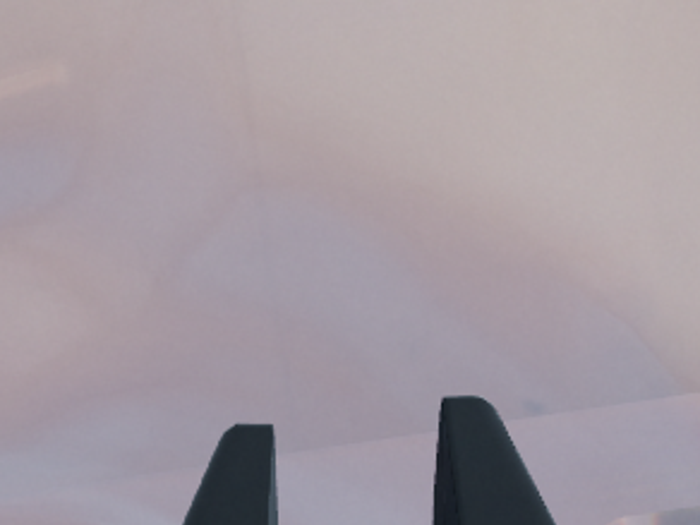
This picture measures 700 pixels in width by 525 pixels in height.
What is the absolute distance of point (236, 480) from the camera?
10.4 centimetres

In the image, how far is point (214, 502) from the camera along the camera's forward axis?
0.333 ft

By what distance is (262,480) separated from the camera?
4.09 inches

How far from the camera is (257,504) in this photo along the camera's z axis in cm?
10.1

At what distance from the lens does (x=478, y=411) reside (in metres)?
0.106

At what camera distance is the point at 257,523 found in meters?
0.099
